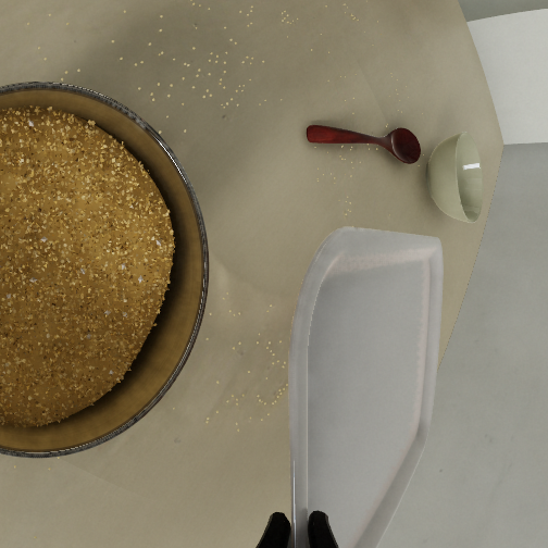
How far forward until the jaws are level with the golden-brown grain seen at column 44, row 241?
1) 0.109 metres
2) 0.060 metres
3) 0.033 metres
4) 0.018 metres
3

the pale green bowl seen at column 446, row 188 relative to the jaws, all three axes please
1) right 0.172 metres, then down 0.152 metres, then forward 0.334 metres
2) right 0.172 metres, then up 0.152 metres, then forward 0.334 metres
3) left 0.172 metres, then up 0.152 metres, then forward 0.334 metres
4) left 0.172 metres, then down 0.152 metres, then forward 0.334 metres
2

The dark red spoon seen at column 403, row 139, left of the hand or right of it?
1) left
2) right
2

Is the golden-brown grain seen at column 44, row 241 sitting left or right of the fingertips?
1) left
2) right
1

Would moving the gripper 0.21 metres in its pointing direction leave it still before the dark red spoon?
1) No
2) Yes
2

